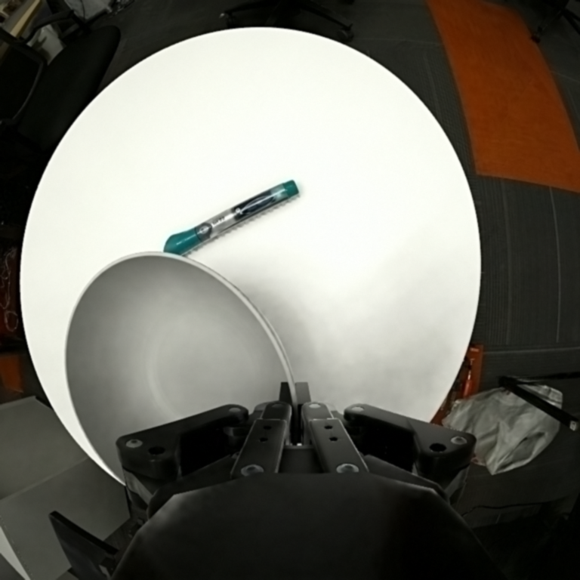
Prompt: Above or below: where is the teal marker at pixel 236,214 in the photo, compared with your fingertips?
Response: above

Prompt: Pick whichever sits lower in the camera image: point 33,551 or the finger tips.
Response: point 33,551

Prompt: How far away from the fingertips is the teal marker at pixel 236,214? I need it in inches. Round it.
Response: 6

